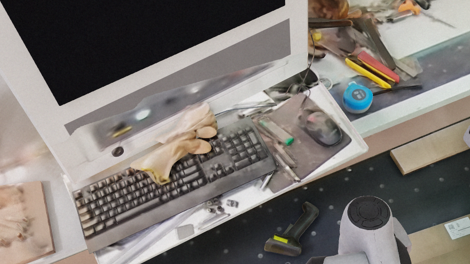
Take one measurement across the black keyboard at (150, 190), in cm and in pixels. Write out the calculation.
Real span ≈ 43.7 cm
Edges: (80, 223), (263, 140)
Span in the image = sqrt((263 - 80)^2 + (223 - 140)^2) = 201 px
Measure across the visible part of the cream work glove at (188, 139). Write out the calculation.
Real span ≈ 19.8 cm
Edges: (148, 174), (215, 116)
Span in the image = sqrt((215 - 148)^2 + (174 - 116)^2) = 89 px
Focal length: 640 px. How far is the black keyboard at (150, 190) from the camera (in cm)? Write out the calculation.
Depth = focal length * real span / span in the image = 640 * 43.7 / 201 = 139.1 cm
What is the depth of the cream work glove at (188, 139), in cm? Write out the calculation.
Depth = focal length * real span / span in the image = 640 * 19.8 / 89 = 142.4 cm
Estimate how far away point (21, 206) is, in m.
1.517
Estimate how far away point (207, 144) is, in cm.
143.3
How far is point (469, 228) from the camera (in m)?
1.511
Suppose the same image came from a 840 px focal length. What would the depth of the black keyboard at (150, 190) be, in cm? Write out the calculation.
Depth = focal length * real span / span in the image = 840 * 43.7 / 201 = 182.6 cm
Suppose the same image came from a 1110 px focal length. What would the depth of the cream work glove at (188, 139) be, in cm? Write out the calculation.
Depth = focal length * real span / span in the image = 1110 * 19.8 / 89 = 246.9 cm
